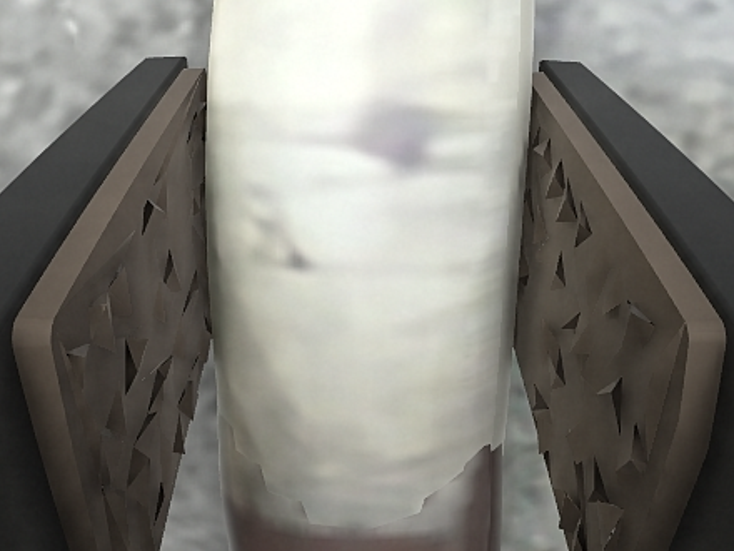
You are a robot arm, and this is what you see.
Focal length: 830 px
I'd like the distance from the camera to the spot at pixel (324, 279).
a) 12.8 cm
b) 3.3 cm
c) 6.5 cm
c
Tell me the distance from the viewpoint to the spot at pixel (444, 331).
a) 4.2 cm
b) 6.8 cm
b
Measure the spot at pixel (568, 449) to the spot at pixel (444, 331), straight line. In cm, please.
1.6 cm.
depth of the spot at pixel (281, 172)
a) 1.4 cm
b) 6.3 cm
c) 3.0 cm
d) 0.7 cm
b
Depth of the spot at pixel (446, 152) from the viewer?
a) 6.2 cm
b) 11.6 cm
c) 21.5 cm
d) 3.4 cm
a
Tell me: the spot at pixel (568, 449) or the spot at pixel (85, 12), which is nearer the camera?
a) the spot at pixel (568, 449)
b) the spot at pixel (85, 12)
a
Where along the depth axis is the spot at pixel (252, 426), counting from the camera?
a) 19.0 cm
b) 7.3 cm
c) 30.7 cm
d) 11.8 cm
b
